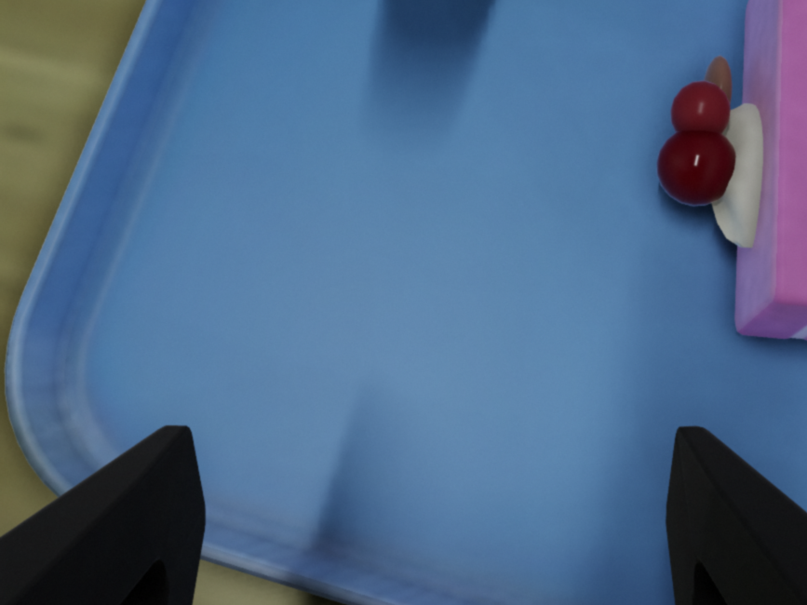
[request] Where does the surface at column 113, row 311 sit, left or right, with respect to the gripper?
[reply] Left
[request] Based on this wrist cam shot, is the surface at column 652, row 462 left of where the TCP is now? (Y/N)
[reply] N
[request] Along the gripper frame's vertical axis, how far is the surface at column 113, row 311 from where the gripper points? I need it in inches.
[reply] Down: 0.8in
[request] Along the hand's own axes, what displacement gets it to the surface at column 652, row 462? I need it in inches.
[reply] Right: 1.4in, down: 1.5in, forward: 1.8in
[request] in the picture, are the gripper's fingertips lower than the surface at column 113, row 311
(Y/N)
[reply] Y
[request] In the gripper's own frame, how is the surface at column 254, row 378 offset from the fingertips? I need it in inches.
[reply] Left: 1.3in, down: 1.2in, forward: 2.2in
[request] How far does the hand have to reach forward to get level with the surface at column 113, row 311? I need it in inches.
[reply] 2.6in
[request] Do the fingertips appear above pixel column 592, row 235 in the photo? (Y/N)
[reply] N
